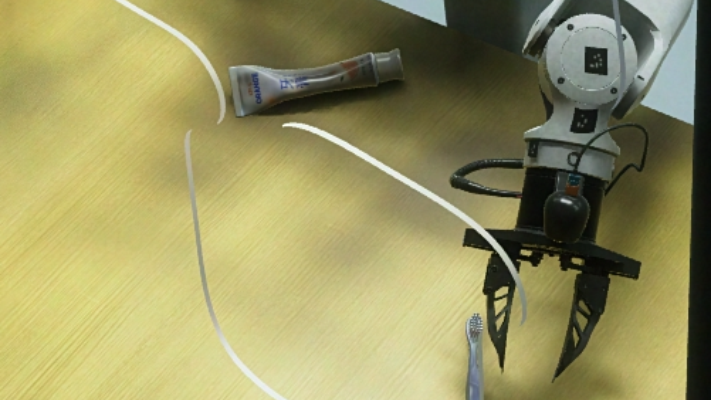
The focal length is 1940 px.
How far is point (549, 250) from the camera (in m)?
1.610
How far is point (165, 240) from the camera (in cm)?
183.0
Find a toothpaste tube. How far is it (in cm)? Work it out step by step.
Location: (258, 95)
Opposite edges: (231, 92), (377, 69)
Apparent span = sqrt((377 - 231)^2 + (92 - 69)^2) = 148 px
Real span ≈ 14.8 cm
Depth = focal length * real span / apparent span = 1940 * 14.8 / 148 = 194.0 cm
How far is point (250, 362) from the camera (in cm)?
173.0
